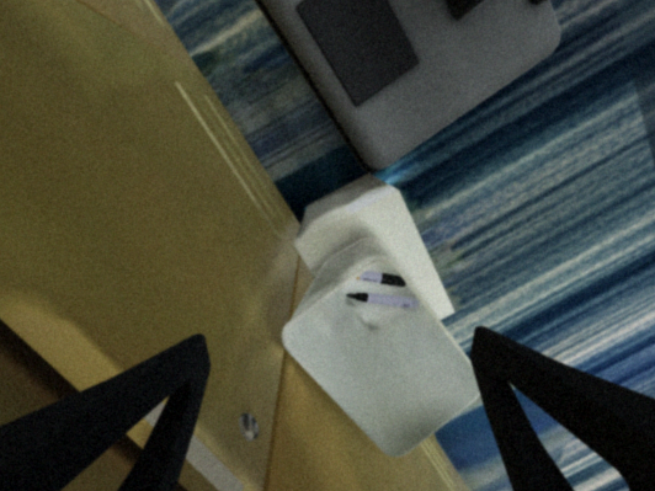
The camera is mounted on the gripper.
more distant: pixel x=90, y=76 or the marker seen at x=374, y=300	The marker seen at x=374, y=300.
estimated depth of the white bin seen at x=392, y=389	19 inches.
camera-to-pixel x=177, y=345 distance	4 inches.
